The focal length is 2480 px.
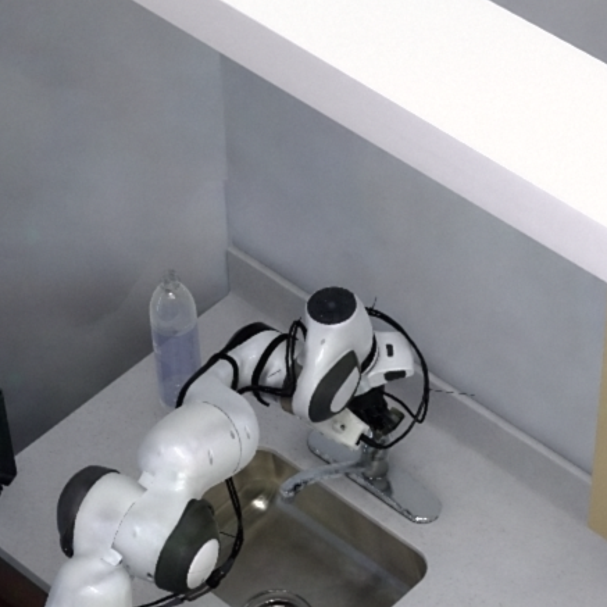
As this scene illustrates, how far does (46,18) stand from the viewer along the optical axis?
3696 mm

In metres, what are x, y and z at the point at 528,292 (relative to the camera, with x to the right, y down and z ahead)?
(0.321, -0.016, 3.534)

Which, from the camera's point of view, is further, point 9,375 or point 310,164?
point 9,375

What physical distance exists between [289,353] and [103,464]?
1.966 feet

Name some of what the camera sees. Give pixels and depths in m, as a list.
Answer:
- tap plate (388,491): 3.780 m
- chrome tap spout (300,484): 3.626 m
- clear bottle (182,318): 3.761 m

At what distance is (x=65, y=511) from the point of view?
309.5 centimetres

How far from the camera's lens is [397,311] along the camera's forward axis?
149.81 inches

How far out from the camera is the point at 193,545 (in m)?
3.038

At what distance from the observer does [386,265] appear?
3756mm

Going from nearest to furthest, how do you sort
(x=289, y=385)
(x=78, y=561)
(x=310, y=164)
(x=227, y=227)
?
(x=78, y=561)
(x=289, y=385)
(x=310, y=164)
(x=227, y=227)

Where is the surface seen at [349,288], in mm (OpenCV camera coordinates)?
(71, -24, 3866)

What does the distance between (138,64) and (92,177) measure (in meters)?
0.243

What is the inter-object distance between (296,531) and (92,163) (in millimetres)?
665

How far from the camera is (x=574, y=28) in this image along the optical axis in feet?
10.322

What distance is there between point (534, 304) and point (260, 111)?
53.9 cm

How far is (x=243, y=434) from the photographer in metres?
3.156

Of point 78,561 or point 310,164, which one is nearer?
point 78,561

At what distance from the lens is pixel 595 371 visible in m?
3.526
